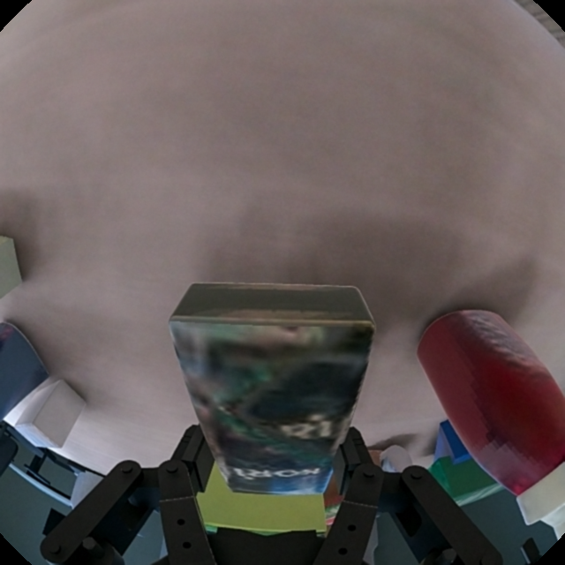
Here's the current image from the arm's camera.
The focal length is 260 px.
The left-right offset of the small white box at pixel x=58, y=411 with respect to the end effector is 20.6 centimetres left.
Along where the gripper points, the separation between its tips and the small white box at pixel x=58, y=411 is 3.4 centimetres.
The gripper, to aim squarely at the small white box at pixel x=58, y=411, must move in the image down.
